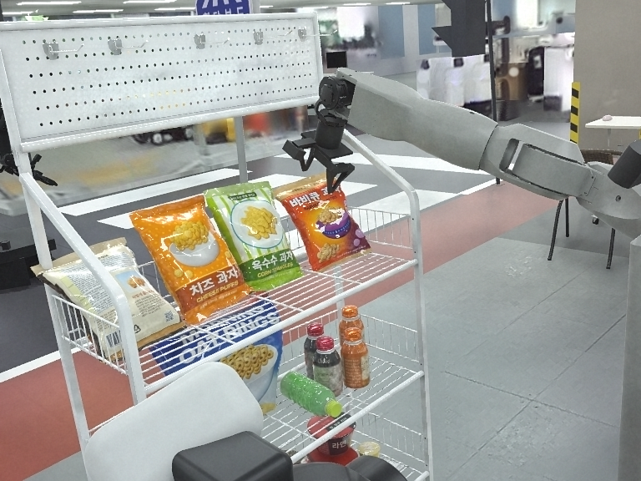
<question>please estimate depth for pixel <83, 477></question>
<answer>7 feet</answer>
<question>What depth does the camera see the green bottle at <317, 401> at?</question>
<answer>4 feet</answer>
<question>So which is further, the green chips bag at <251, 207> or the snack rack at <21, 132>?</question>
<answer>The green chips bag</answer>
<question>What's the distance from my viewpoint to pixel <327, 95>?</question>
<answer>4 feet</answer>
